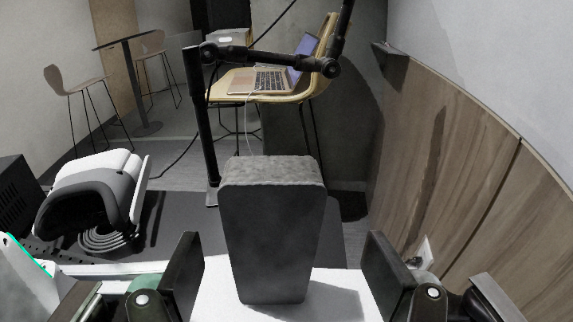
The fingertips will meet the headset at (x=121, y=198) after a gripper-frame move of 20.5 cm left, 6.3 cm down and 17.5 cm forward.
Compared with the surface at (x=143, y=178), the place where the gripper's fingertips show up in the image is lower.
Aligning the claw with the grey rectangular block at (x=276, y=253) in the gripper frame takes 0.2 cm left and 2.5 cm down.
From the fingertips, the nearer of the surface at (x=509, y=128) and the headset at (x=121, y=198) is the headset at (x=121, y=198).
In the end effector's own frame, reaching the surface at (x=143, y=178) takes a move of 19.2 cm left, 5.4 cm down and 22.6 cm forward.
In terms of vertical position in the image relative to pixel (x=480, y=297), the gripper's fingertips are further up.
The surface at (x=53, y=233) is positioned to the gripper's left.
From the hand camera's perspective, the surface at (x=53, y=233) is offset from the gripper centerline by 11.1 cm down.
